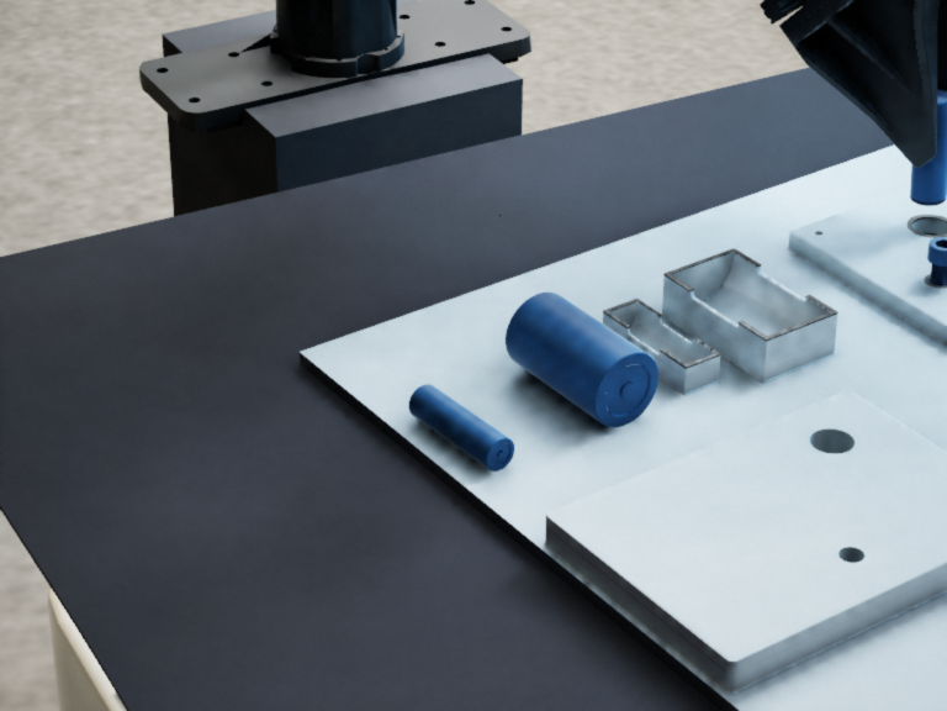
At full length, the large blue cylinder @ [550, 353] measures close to 6.6cm.
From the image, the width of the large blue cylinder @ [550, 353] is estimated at 3.3cm.
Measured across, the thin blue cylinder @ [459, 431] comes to 1.4cm.
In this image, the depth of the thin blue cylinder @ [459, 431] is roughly 94.9cm.
